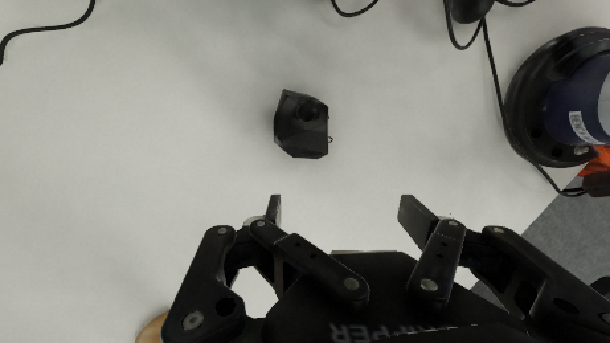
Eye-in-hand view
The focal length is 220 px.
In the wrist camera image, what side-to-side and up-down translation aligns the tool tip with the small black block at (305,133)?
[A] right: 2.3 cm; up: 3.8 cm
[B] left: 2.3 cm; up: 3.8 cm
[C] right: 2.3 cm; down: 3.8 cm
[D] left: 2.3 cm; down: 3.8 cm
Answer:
B
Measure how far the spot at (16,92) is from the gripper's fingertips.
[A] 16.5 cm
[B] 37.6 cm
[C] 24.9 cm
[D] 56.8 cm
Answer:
B
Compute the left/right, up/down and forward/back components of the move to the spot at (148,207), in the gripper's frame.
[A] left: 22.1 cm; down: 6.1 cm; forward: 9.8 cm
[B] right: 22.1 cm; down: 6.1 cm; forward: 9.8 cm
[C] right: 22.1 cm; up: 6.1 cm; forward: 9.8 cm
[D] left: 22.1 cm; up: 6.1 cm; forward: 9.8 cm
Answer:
A
